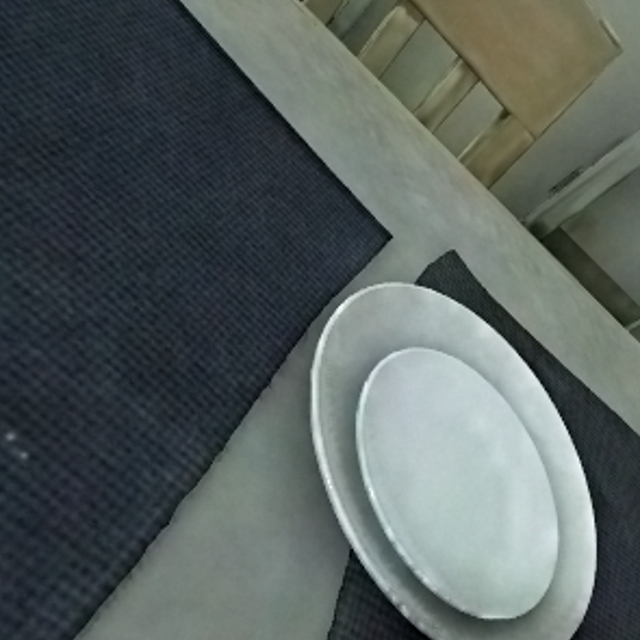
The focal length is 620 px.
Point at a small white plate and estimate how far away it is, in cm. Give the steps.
Pixel: (484, 523)
Opposite edges: (392, 353), (522, 613)
Apparent size = sqrt((522 - 392)^2 + (613 - 353)^2) = 291 px
Physical size ≈ 13.7 cm
Depth = focal length * physical size / apparent size = 620 * 13.7 / 291 = 29.2 cm
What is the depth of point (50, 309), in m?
0.216
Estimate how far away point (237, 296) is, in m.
0.278
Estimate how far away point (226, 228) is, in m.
0.291
